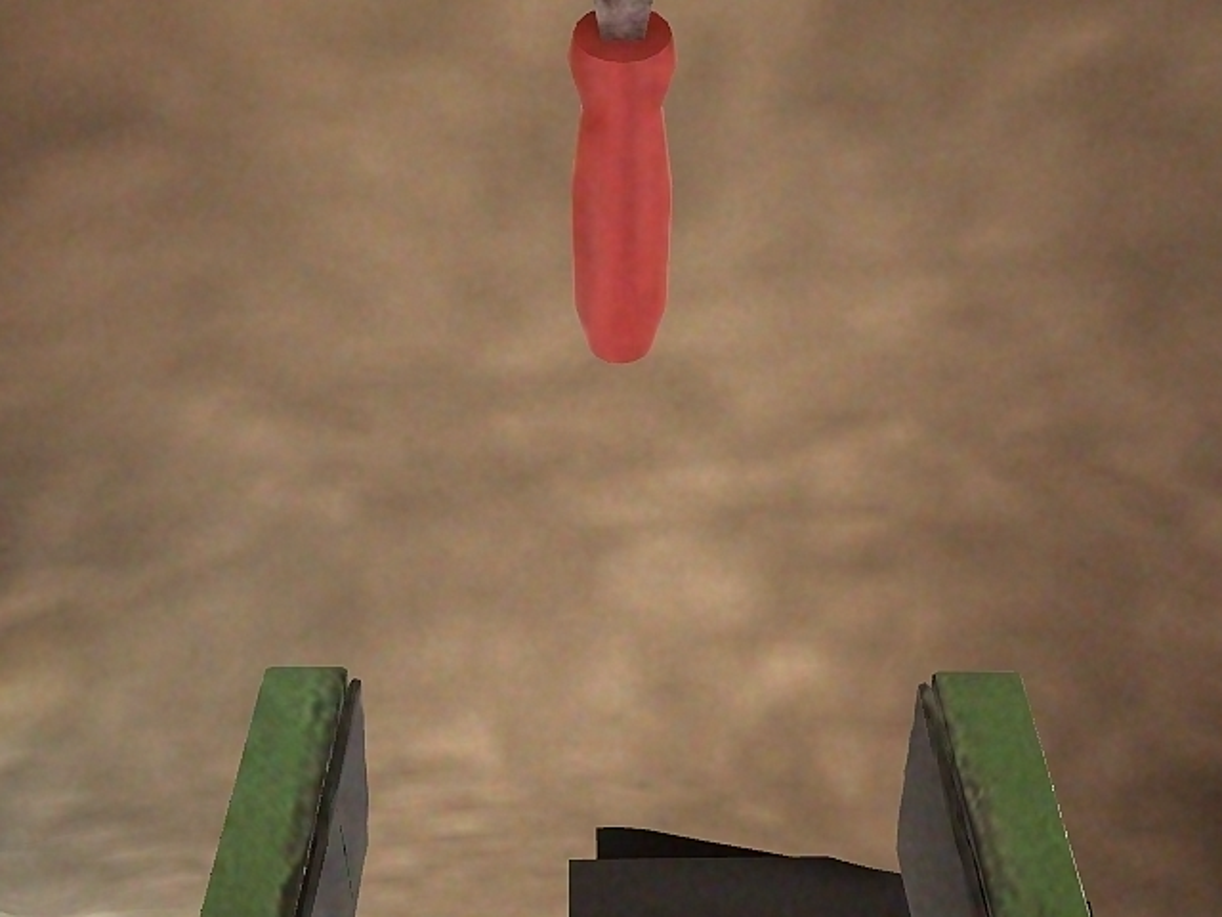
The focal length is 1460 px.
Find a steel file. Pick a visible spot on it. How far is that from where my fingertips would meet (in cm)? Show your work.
Where the fingertips would meet: at (637, 742), depth ≈ 13.3 cm
Steel file: at (625, 281), depth ≈ 23.4 cm
Forward = object depth - fingertip depth = 23.4 - 13.3 = 10.1 cm
Right of the fingertips ≈ 0.0 cm
Down from the fingertips ≈ -5.4 cm
Distance = sqrt(forward^2 + right^2 + down^2) = sqrt(10.1^2 + 0.0^2 + (-5.4)^2) = 11.5 cm
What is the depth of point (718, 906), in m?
0.38
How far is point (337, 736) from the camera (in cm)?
11.9
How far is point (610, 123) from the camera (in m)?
0.21
